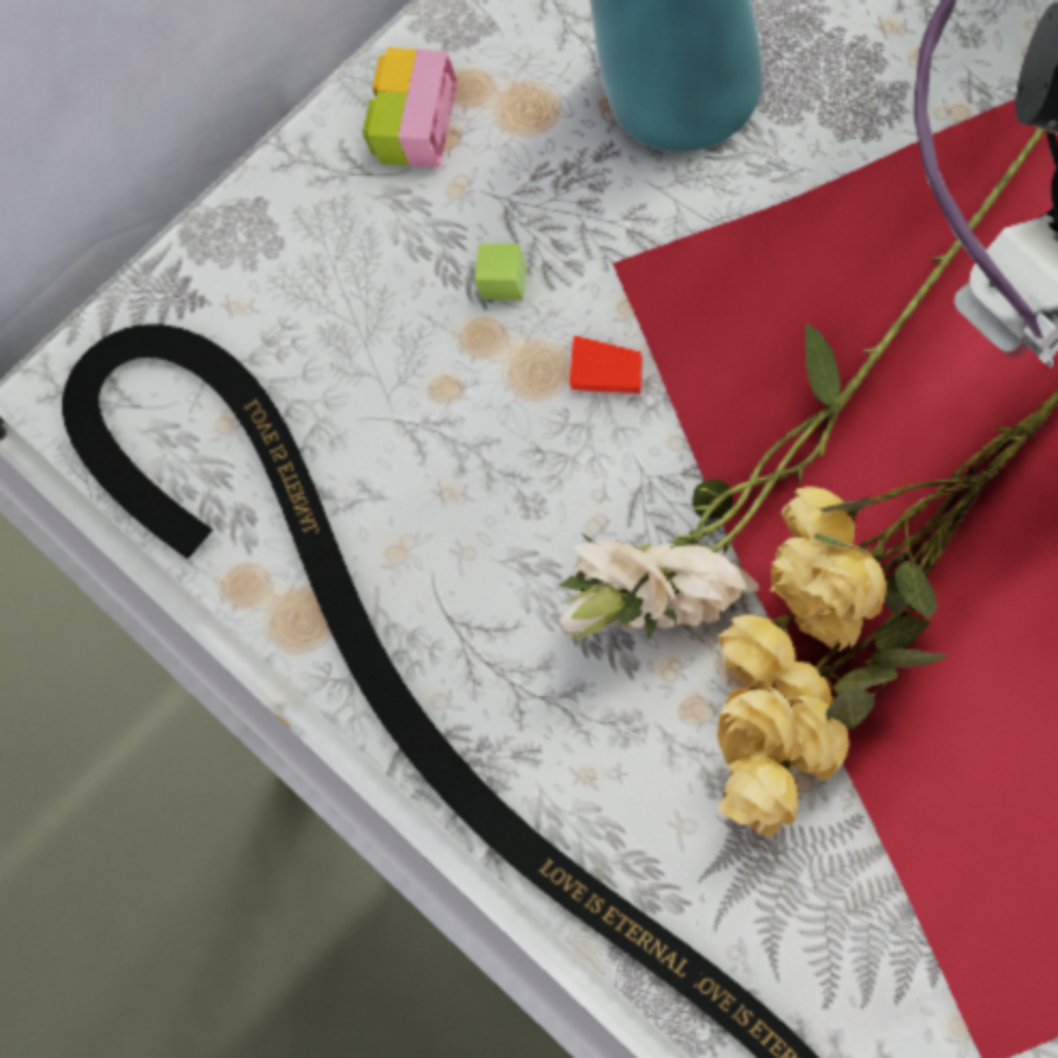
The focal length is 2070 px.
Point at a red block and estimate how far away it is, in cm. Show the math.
Position in the image: (611, 365)
Opposite edges: (572, 363), (642, 367)
Size in the image = sqrt((642 - 572)**2 + (367 - 363)**2) = 70 px
Actual size ~ 4.2 cm
Distance from the camera = focal length * actual size / size in the image = 2070 * 4.2 / 70 = 124.2 cm
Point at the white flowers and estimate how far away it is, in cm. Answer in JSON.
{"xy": [645, 598], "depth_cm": 111.0}
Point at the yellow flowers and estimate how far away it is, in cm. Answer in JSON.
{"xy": [808, 735], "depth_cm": 108.9}
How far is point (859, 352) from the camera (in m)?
1.22
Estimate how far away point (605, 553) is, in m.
1.11
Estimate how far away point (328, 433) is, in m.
1.23
